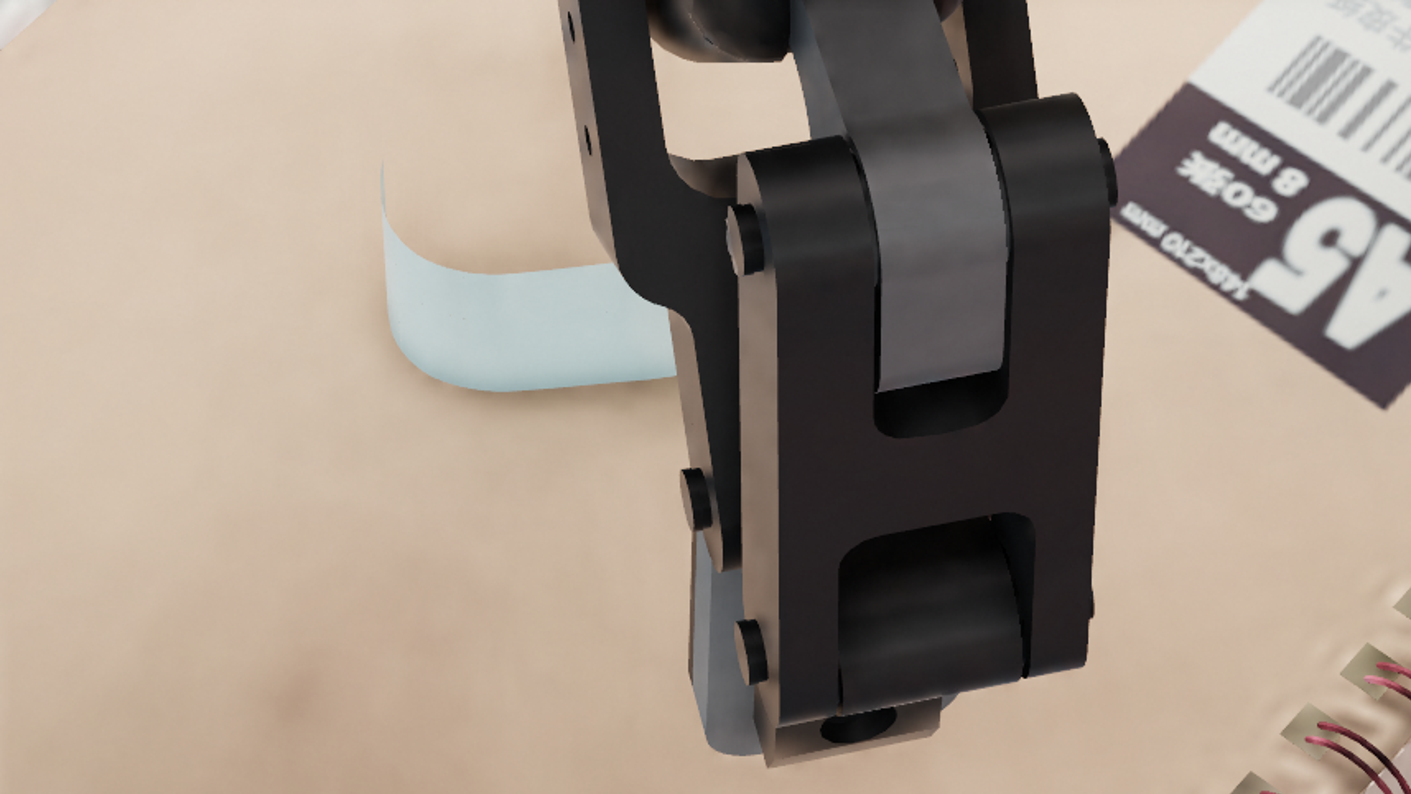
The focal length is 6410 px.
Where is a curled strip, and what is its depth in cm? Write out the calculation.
Location: (572, 335)
Edges: (385, 258), (652, 378)
Size in pixels = sqrt((652 - 385)^2 + (378 - 258)^2) = 293 px
Physical size: about 2.8 cm
Depth = focal length * physical size / size in pixels = 6410 * 2.8 / 293 = 61.3 cm
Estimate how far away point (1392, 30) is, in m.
0.616
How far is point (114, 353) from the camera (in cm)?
59.2
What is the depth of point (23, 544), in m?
0.581
